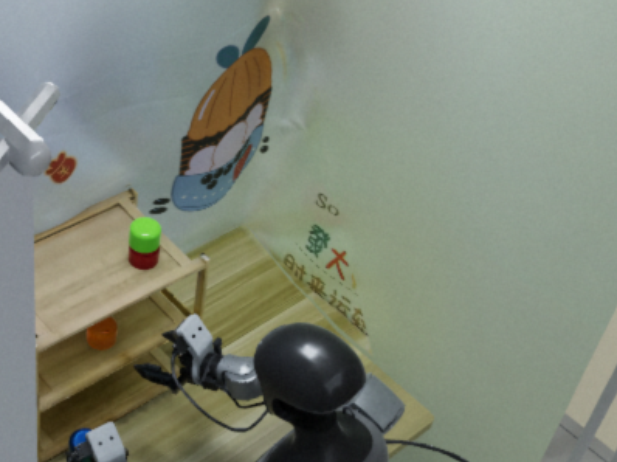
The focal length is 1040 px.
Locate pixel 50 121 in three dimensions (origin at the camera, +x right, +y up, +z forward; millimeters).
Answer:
(-402, 170, 1596)

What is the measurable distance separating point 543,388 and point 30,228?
1386mm

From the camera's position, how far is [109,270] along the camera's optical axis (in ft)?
5.606

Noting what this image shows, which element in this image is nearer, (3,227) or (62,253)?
(3,227)

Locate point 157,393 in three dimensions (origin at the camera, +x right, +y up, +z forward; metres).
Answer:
(-0.274, -0.293, 1.883)

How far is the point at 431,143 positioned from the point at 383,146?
0.386 ft

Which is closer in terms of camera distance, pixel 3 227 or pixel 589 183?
pixel 3 227

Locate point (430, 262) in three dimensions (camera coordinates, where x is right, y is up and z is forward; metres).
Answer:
(0.220, -0.057, 1.900)

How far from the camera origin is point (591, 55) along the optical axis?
58.68 inches

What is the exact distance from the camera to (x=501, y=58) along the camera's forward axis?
1606 mm

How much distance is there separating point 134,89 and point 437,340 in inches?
28.95

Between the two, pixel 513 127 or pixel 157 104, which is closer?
pixel 513 127

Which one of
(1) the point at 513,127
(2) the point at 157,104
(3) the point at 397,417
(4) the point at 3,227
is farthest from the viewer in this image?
(2) the point at 157,104

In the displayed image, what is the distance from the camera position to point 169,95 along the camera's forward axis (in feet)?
5.794

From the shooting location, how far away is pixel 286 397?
1.311 meters

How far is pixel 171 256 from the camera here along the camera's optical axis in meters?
1.755

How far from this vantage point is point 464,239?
1.815 meters

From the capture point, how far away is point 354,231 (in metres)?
2.028

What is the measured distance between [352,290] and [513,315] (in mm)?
399

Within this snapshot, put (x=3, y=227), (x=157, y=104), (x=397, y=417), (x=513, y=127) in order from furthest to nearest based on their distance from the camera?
1. (x=157, y=104)
2. (x=513, y=127)
3. (x=397, y=417)
4. (x=3, y=227)

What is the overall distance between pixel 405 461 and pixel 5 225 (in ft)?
5.577

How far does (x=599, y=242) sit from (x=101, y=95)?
81.4cm

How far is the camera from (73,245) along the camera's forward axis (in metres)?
1.735
